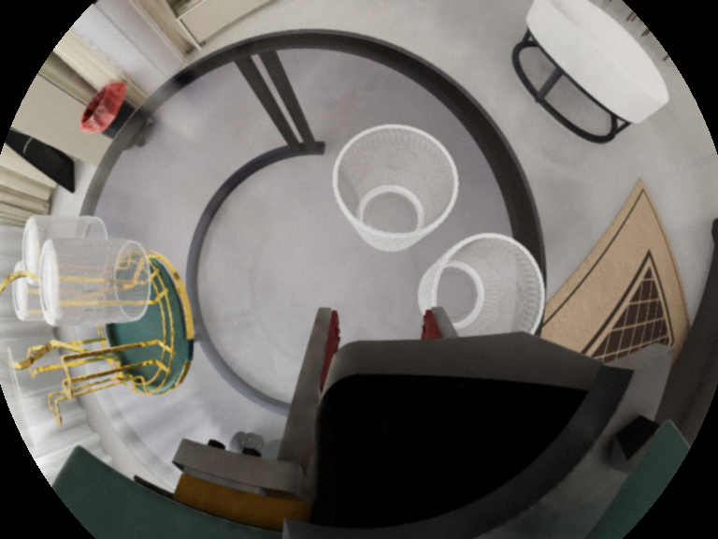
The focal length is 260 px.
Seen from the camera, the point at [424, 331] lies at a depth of 10.0 centimetres.
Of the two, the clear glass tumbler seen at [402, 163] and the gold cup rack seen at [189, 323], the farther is the gold cup rack.
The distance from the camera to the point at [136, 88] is 66.0 centimetres.
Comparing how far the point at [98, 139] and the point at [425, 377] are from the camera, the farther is the point at [98, 139].
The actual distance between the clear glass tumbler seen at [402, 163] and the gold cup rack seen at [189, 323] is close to 27.7 centimetres.
